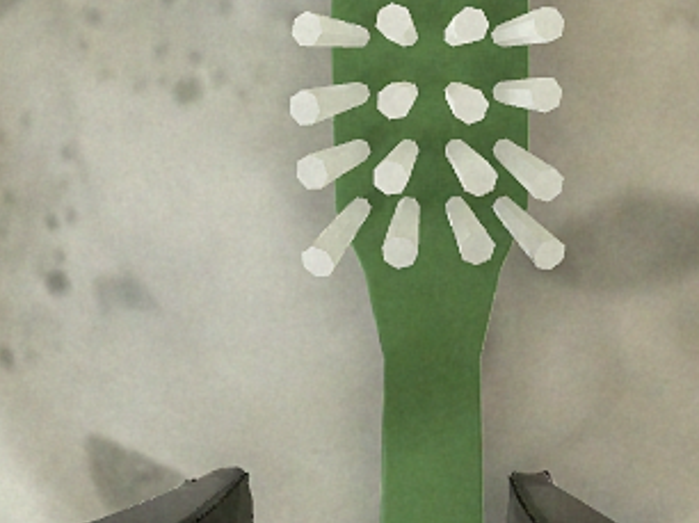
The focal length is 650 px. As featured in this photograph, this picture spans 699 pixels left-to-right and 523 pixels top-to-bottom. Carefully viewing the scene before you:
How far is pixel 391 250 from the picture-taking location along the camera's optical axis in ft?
0.231

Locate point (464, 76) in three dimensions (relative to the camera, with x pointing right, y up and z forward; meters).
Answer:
(0.014, 0.023, 0.078)

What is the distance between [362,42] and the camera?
76mm

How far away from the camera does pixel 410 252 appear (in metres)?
0.070

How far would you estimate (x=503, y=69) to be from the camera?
3.02 inches

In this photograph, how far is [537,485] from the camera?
70 mm

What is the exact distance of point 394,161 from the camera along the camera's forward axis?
6.9 cm

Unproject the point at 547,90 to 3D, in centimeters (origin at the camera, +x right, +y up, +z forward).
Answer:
(2.1, 1.8, 6.5)

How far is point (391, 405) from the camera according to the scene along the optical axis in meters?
0.086

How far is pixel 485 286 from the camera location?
82 millimetres

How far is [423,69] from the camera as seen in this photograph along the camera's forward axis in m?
0.078

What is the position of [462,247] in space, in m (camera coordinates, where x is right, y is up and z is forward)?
(0.012, 0.001, 0.069)
